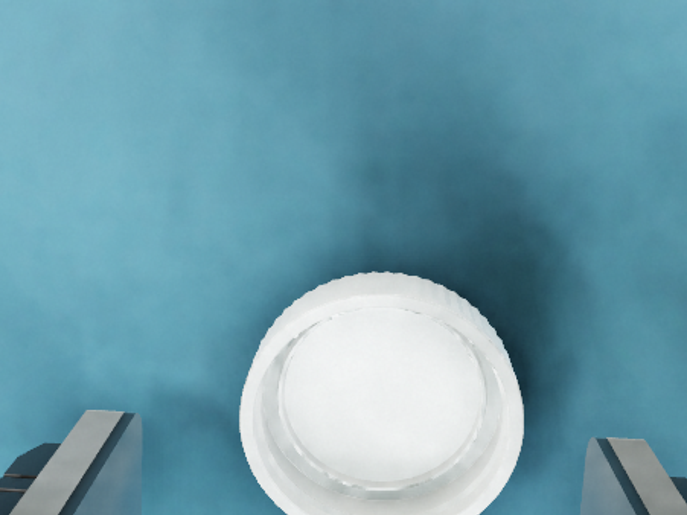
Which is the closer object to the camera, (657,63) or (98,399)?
(657,63)

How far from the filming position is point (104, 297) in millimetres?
165

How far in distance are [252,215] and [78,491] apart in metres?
0.050

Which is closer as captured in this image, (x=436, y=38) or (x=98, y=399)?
(x=436, y=38)

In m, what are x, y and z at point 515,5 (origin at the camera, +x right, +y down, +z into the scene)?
(0.023, -0.033, 0.148)

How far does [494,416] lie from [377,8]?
6.2 centimetres

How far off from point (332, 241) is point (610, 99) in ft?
0.141

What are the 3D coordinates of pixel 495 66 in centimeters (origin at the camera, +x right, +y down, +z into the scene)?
(2.0, -2.6, 15.1)

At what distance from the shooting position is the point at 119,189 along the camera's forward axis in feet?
0.522

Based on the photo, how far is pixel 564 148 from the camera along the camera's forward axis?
0.154 m

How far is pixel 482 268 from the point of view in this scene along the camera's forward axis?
0.161 meters

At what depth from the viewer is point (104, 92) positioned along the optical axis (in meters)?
0.154

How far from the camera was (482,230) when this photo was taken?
15.9 centimetres

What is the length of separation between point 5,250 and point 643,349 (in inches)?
3.70

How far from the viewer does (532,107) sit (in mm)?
153

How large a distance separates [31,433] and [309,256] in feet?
0.172

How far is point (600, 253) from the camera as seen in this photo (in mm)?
159

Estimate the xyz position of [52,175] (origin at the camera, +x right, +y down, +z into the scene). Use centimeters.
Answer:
(-4.1, -1.2, 15.9)

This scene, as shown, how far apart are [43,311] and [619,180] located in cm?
8.5

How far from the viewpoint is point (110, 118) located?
15.6 centimetres
